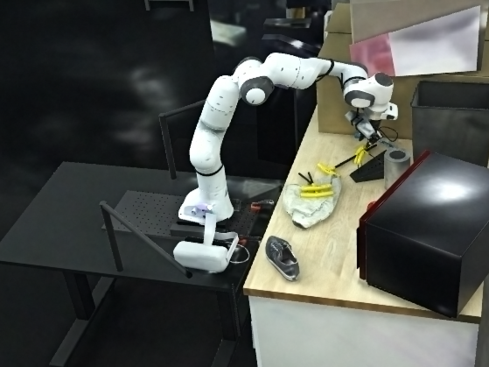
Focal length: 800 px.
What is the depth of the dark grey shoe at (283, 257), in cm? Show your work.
Physical span ≈ 8.5 cm
Opposite edges: (274, 267), (291, 250)
Span in pixels = √((291 - 274)² + (267 - 250)²) = 24 px
Depth = focal length × physical span / span in pixels = 800 × 8.5 / 24 = 283.3 cm
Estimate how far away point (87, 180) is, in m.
3.66
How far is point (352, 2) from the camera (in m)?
3.06
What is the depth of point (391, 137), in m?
3.48
